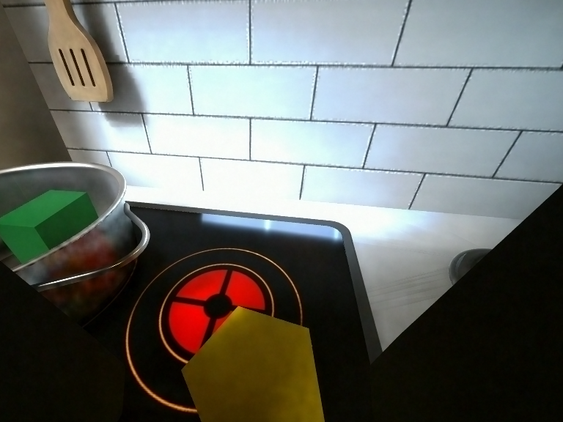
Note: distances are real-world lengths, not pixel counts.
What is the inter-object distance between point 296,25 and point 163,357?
20.9cm

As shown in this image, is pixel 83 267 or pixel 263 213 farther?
pixel 263 213

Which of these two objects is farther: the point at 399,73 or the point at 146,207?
the point at 146,207

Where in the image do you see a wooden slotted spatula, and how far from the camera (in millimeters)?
[78, 69], 156 millimeters

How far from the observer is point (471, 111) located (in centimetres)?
18.2

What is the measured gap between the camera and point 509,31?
157mm

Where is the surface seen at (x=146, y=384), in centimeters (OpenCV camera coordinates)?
(-5.7, 7.3, 9.0)

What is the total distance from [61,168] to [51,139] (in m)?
0.100

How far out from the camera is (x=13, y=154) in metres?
0.168

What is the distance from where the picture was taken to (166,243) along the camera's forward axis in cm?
15.9

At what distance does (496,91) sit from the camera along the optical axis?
17.4 cm

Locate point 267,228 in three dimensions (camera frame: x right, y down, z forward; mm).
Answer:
(-15, 14, 184)

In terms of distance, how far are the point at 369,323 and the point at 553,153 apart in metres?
0.194

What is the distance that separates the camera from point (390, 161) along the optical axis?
0.204m

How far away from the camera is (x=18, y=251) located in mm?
114

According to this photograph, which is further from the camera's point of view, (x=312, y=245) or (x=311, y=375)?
(x=312, y=245)

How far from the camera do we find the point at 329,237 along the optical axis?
0.590ft

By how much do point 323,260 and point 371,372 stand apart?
99mm
